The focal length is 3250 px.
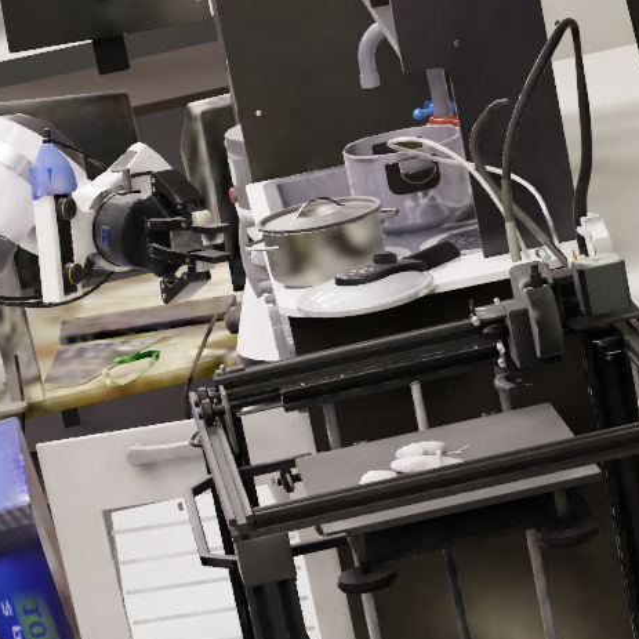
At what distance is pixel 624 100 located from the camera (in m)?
3.928

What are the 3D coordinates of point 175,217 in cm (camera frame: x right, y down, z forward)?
(-14.1, -10.0, 318.5)

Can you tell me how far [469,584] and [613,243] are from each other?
371mm

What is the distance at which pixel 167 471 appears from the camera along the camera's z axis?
3.139 metres

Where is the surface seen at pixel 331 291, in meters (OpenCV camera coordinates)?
(0.011, -0.025, 2.982)

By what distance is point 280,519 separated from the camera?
2551 millimetres

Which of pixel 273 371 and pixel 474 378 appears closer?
pixel 273 371

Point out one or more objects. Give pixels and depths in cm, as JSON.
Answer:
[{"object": "silver metal pot", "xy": [349, 249], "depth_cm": 307.2}, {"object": "silver metal lid", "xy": [316, 220], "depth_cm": 308.7}]

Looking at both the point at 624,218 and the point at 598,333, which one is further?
the point at 624,218

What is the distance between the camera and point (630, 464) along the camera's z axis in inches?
117.50

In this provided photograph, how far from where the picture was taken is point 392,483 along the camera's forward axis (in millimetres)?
2550

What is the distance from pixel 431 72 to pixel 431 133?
0.608 feet

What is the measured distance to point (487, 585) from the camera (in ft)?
10.281

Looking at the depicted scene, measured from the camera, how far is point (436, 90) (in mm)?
3473

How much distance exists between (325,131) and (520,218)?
0.726 metres

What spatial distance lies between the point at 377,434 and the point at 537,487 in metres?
0.474

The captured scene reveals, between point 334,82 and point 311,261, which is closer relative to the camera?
point 311,261

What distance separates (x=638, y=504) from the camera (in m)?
2.994
